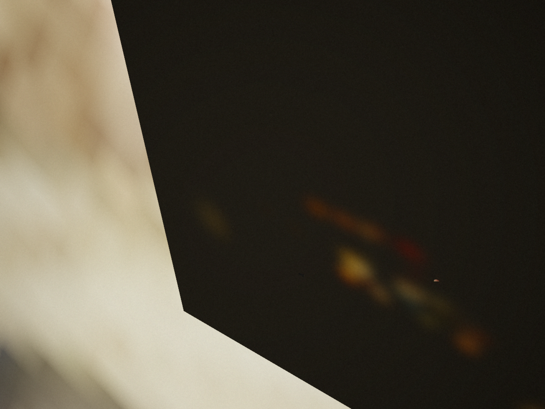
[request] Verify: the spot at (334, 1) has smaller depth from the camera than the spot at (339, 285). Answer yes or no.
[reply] yes
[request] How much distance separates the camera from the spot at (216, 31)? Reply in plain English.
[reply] Approximately 7.9 ft.
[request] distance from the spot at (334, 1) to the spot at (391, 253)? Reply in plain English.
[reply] Just about 3.3 ft.
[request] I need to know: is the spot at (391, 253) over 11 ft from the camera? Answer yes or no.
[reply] no
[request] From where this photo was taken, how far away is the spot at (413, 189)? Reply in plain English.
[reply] About 7.3 ft.
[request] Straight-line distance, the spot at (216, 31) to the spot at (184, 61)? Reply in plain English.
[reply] Best guess: 0.9 ft.
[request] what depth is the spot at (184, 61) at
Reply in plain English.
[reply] Estimated at 8.7 ft.
